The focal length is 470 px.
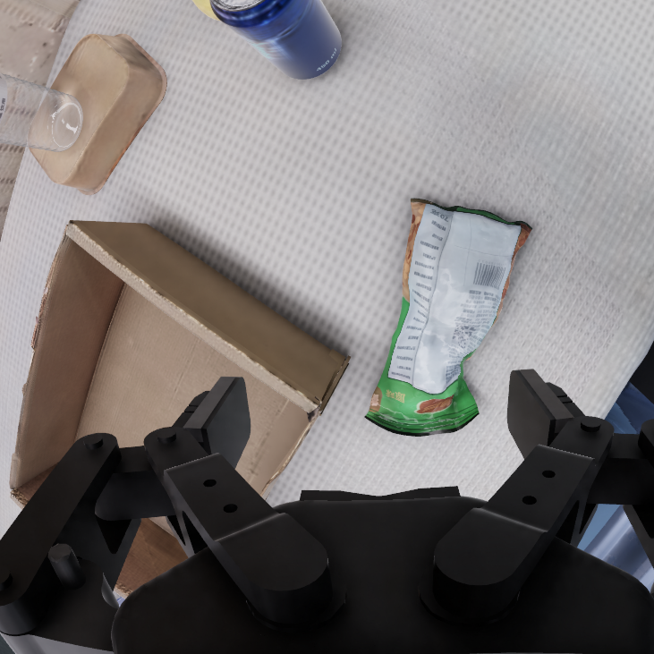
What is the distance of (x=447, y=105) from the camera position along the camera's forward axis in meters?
0.36

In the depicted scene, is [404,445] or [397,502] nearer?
[397,502]

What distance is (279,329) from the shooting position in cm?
40.6

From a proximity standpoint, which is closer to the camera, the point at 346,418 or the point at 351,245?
the point at 351,245

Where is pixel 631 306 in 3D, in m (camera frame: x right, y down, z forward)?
(0.274, -0.013, 0.359)

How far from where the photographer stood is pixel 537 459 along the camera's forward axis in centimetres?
8.0

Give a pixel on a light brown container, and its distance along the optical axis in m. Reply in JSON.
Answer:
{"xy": [115, 84], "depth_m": 0.381}

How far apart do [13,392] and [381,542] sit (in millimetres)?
691

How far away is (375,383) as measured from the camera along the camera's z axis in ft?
1.43

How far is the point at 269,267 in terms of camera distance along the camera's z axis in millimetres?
433

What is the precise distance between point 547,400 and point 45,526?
121mm

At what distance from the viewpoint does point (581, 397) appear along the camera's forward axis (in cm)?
39.0

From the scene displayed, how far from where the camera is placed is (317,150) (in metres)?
0.40

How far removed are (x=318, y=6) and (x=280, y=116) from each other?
0.413 ft

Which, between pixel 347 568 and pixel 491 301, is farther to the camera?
pixel 491 301

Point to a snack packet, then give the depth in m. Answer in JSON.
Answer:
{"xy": [448, 281], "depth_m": 0.356}

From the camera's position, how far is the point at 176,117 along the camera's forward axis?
42.4 cm

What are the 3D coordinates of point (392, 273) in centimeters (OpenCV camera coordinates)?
(5.7, -4.7, 40.6)

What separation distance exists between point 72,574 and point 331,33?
0.38 meters
